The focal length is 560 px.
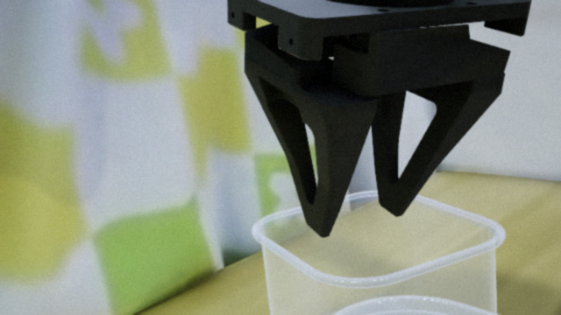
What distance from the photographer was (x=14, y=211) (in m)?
0.26

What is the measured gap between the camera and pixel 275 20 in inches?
7.36

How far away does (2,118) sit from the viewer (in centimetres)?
24.9

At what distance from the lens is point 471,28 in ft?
1.61

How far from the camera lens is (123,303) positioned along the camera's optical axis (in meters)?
0.30

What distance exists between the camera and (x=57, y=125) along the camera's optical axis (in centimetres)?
26.2

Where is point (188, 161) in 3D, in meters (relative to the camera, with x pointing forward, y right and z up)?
(0.321, -0.052, -0.002)

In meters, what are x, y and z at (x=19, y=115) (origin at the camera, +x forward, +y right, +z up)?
(0.252, -0.116, 0.019)

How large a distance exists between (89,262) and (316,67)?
15.8cm

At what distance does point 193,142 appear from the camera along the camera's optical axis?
0.32 m

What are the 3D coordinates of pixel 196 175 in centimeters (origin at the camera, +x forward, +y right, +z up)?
(32.7, -4.8, -1.0)

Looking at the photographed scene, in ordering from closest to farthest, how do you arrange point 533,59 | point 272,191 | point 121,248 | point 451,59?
point 451,59, point 121,248, point 272,191, point 533,59

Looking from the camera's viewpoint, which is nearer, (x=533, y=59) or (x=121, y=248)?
(x=121, y=248)

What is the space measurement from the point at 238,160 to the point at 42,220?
0.14 meters

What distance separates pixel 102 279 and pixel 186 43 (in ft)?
0.45

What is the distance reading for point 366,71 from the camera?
18.7 cm

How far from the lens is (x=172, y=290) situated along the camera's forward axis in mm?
320

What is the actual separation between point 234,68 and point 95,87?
0.348 feet

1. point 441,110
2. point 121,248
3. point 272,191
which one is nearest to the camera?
point 441,110

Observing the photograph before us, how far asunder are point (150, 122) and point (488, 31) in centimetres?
31.8

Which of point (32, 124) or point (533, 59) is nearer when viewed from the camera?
point (32, 124)

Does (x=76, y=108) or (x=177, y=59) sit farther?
(x=177, y=59)

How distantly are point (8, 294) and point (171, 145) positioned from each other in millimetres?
109
